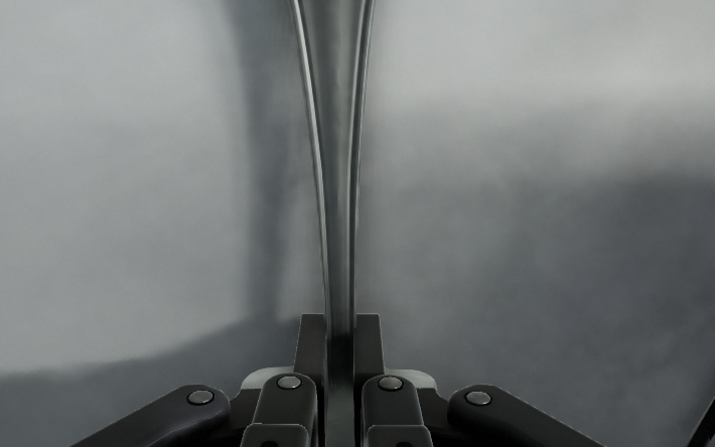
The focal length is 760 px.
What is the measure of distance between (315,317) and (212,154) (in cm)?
5.2

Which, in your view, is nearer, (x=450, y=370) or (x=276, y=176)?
(x=276, y=176)

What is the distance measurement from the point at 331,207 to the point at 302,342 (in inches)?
1.36

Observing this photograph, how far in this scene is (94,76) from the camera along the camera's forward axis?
19.7cm

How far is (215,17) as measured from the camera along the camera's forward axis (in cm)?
19.2

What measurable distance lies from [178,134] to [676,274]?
0.487 ft

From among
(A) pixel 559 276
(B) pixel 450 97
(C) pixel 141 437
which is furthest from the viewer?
(A) pixel 559 276

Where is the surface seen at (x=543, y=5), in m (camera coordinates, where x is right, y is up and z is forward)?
(0.047, 0.055, 0.193)

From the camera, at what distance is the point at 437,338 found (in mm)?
230

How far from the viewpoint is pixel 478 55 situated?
0.647 ft

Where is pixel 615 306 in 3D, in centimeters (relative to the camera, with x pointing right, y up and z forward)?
(7.7, -2.5, 22.7)

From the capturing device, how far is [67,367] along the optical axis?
9.07 inches

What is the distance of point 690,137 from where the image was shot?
20.7 centimetres

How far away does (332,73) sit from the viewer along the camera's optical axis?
0.592 feet

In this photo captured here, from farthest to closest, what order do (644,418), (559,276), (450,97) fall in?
1. (644,418)
2. (559,276)
3. (450,97)

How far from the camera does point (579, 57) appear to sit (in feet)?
0.650

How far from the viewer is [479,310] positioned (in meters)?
0.226

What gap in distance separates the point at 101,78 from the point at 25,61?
19 millimetres

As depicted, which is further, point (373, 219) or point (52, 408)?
point (52, 408)

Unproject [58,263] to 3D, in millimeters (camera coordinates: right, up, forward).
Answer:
(-86, -11, 217)

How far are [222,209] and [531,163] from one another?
87mm

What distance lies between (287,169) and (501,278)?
0.070 m

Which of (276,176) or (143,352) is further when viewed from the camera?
(143,352)
